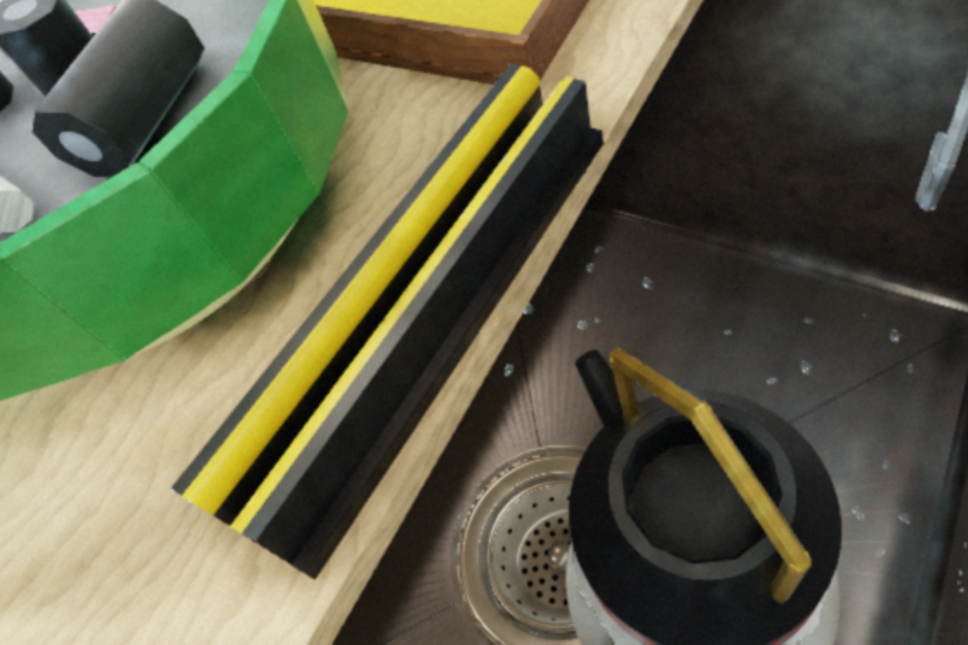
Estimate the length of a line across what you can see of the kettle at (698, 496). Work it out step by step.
Real size ≈ 9.8 cm
Opposite edges: (569, 496), (837, 496)
Apparent size = 837 - 569 = 268 px
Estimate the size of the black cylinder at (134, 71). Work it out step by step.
Real size ≈ 4.9 cm
Opposite edges: (64, 161), (180, 15)
Apparent size = sqrt((180 - 64)^2 + (161 - 15)^2) = 186 px
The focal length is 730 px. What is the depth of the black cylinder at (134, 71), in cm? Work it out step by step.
Depth = focal length * real size / apparent size = 730 * 4.9 / 186 = 19.2 cm
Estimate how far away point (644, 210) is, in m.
0.494
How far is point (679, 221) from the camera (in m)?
0.485
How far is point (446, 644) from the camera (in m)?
0.365
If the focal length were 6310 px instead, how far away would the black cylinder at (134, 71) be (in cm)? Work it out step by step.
Depth = focal length * real size / apparent size = 6310 * 4.9 / 186 = 166.2 cm
